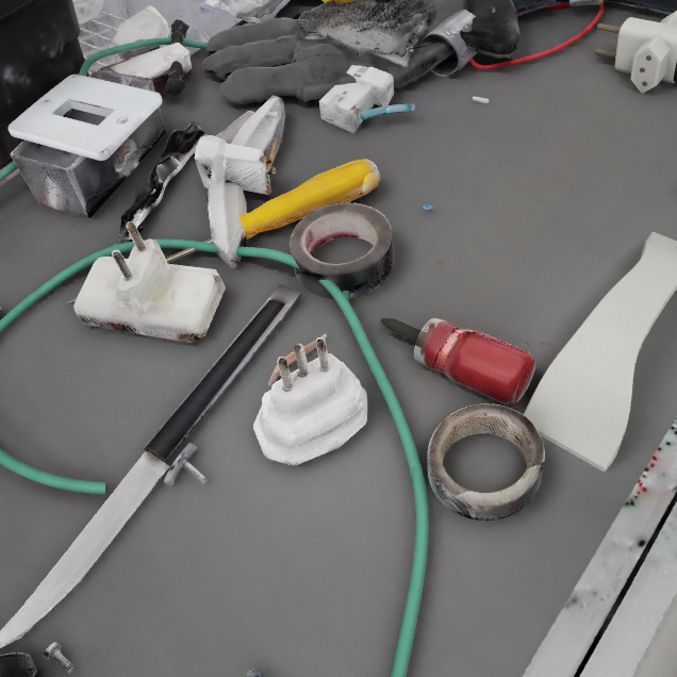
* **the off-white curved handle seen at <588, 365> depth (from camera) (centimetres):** 34.3
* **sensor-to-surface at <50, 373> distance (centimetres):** 41.2
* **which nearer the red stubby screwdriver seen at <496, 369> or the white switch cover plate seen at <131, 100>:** red stubby screwdriver
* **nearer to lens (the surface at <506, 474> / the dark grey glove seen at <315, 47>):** surface at <506, 474>
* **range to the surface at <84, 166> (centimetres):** 46.6
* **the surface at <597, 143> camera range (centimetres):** 48.5
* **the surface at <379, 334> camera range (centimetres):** 40.5
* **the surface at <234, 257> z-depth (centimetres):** 43.9
